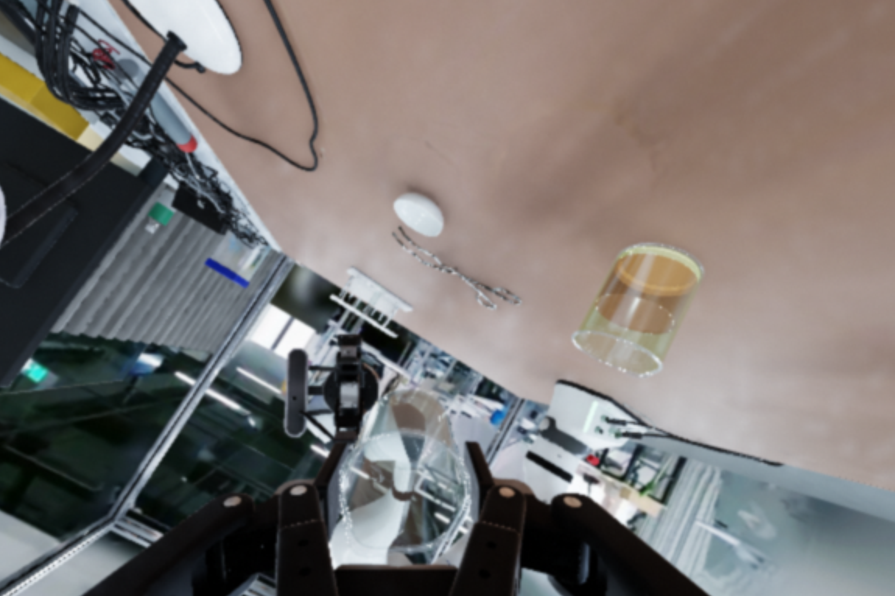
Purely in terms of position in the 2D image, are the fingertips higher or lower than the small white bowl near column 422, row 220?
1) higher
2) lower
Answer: 2
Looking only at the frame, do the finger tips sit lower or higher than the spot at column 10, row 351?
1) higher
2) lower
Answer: 2
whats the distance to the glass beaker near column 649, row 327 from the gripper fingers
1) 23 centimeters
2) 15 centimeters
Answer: 1
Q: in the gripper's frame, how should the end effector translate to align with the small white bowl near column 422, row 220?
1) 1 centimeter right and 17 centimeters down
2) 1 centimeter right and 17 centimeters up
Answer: 2
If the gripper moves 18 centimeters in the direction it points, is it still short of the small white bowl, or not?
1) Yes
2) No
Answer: 1
